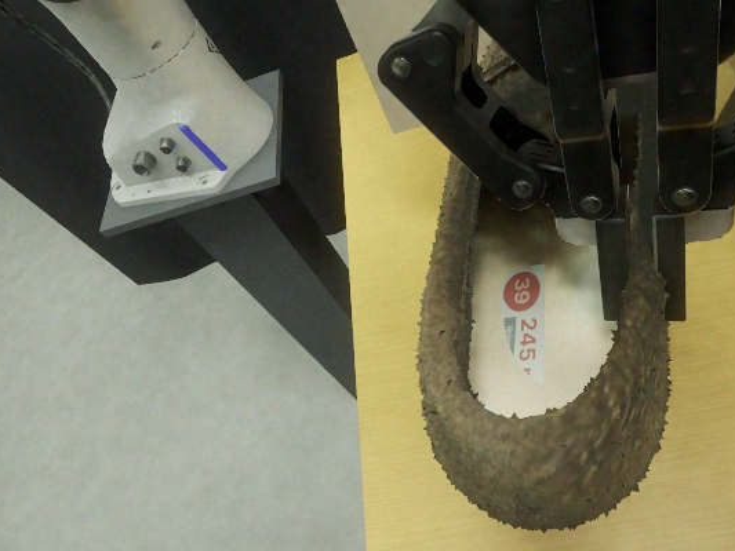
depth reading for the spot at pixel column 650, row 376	16 centimeters.
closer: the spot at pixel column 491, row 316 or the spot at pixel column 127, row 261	The spot at pixel column 491, row 316.
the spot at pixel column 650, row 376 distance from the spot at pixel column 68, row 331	191 centimeters.
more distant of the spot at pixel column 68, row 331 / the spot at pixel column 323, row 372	The spot at pixel column 68, row 331.
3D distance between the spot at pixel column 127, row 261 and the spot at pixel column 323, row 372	69 centimeters.
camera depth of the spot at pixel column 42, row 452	157 centimeters.
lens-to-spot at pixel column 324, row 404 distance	135 centimeters.
